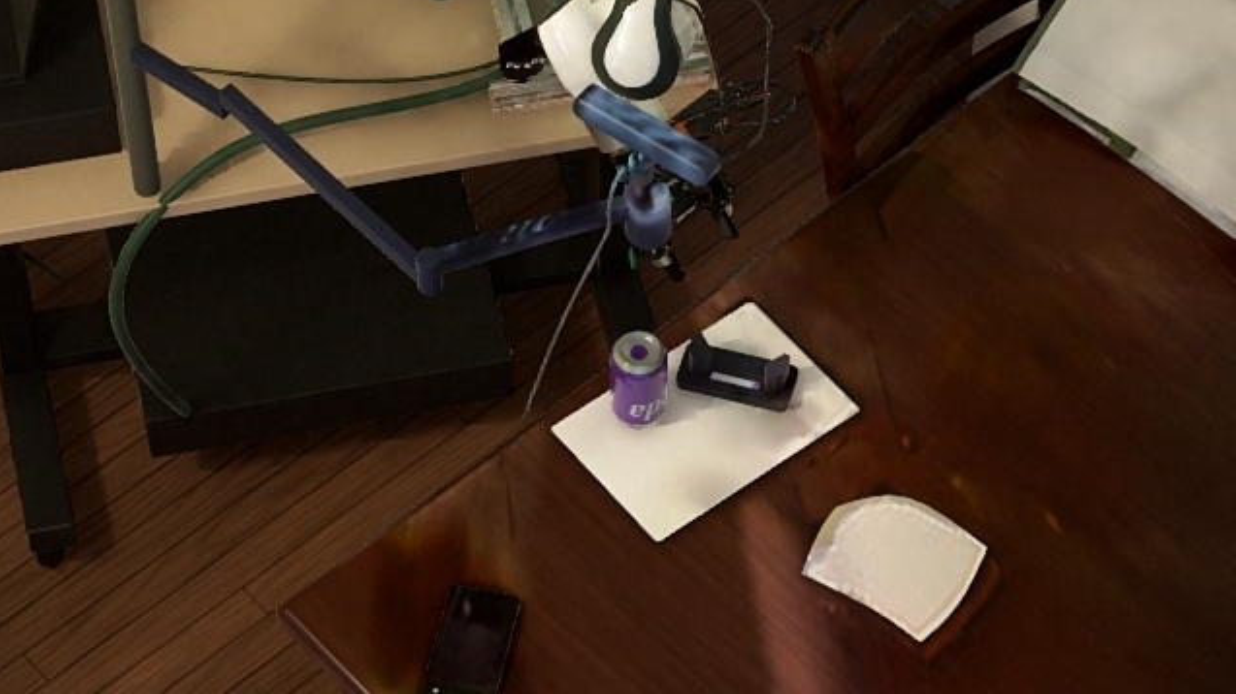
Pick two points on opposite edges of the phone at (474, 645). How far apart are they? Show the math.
Physical size ≈ 8.1 cm
Endpoints: (436, 636), (506, 653)
Apparent size = √((506 − 436)² + (653 − 636)²) = 72 px
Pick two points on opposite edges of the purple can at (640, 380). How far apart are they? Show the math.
Physical size ≈ 6.6 cm
Endpoints: (609, 380), (667, 380)
Apparent size = 667 − 609 = 58 px
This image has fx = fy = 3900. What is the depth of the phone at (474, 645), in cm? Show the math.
Distance = focal length × physical size ÷ apparent size = 3900 × 8.1 ÷ 72 = 438.8 cm
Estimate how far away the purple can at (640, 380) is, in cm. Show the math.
Distance = focal length × physical size ÷ apparent size = 3900 × 6.6 ÷ 58 = 443.8 cm
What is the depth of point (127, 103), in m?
4.561
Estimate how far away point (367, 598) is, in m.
4.403
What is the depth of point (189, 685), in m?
5.214
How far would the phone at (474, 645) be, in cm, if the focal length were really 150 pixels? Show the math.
Distance = focal length × physical size ÷ apparent size = 150 × 8.1 ÷ 72 = 16.9 cm
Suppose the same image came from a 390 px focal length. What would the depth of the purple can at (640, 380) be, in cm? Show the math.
Distance = focal length × physical size ÷ apparent size = 390 × 6.6 ÷ 58 = 44.4 cm
